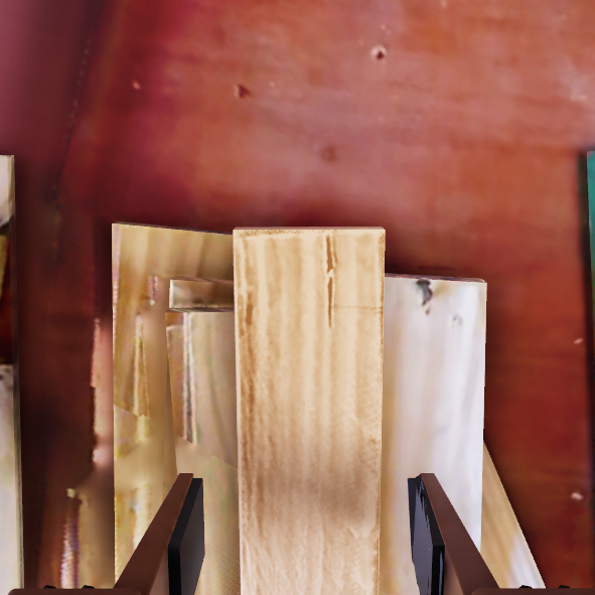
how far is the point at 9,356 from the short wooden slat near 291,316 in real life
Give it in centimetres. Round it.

10 centimetres.

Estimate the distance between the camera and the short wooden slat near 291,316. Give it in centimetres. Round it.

20 centimetres.

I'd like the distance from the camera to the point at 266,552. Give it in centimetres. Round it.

21 centimetres.

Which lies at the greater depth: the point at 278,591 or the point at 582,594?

The point at 278,591.

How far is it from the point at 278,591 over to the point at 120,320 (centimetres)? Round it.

10 centimetres.

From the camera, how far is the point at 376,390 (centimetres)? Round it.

20 centimetres.

